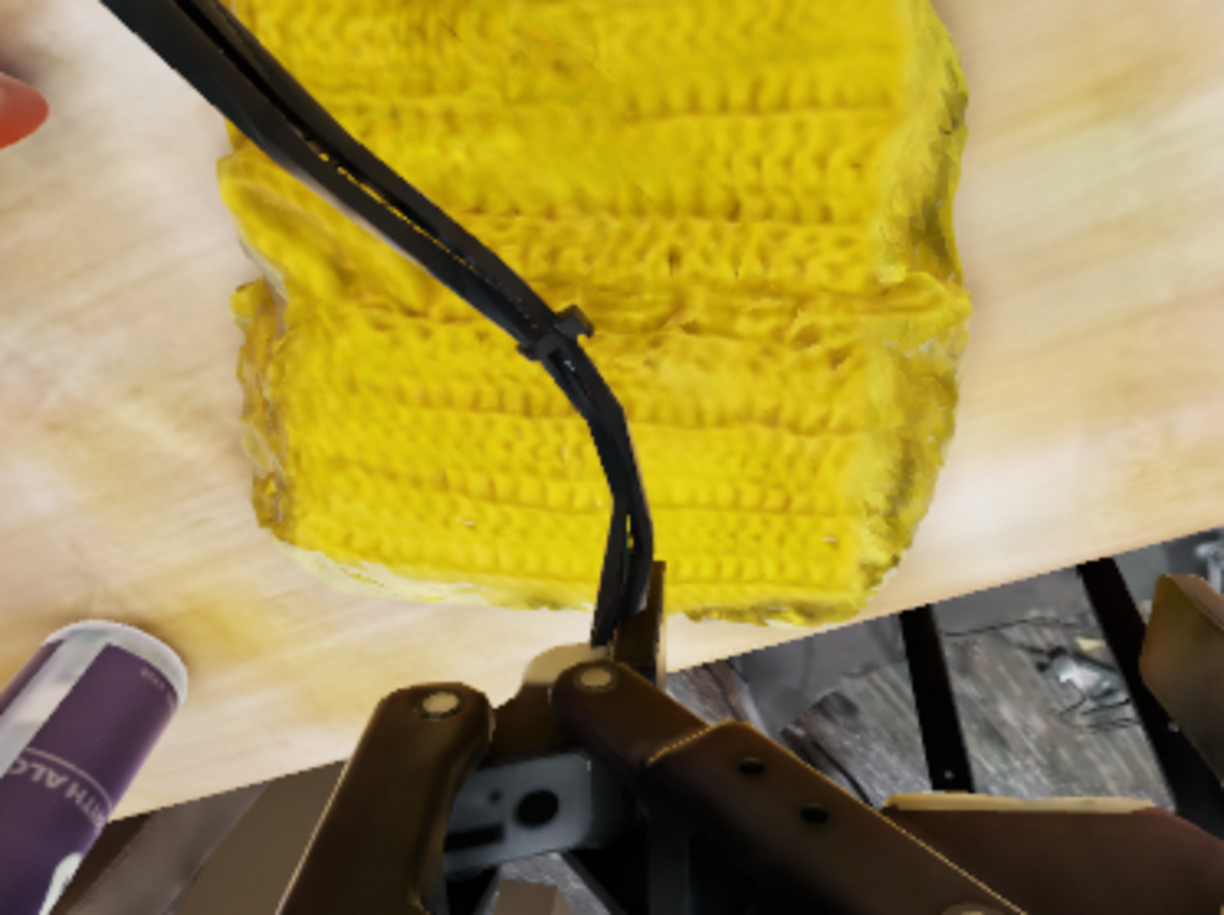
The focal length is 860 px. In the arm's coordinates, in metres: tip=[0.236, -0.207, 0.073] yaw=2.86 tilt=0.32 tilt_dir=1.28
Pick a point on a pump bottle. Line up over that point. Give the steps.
Pump bottle: pixel (4, 785)
Spot straight below the gripper: (858, 409)
Error right in the picture ≈ -0.227 m
Error up in the picture ≈ -0.094 m
Picture right, in the arm's axes = (cos(yaw), sin(yaw)) = (cos(2.86), sin(2.86)) = (-0.961, 0.278)
Picture up, in the arm's axes = (-sin(yaw), cos(yaw)) = (-0.278, -0.961)
Move = error right * picture right + error up * picture up = -0.227 * (-0.961, 0.278) + (-0.094) * (-0.278, -0.961) = (0.244, 0.027) m
Target = tip + move = (0.236, -0.207) + (0.244, 0.027) = (0.480, -0.180) m
Distance to move = sqrt(0.244^2 + 0.027^2) = 0.245 m
Lined up already (within 0.02 m)? 0.245 >= 0.02, so no
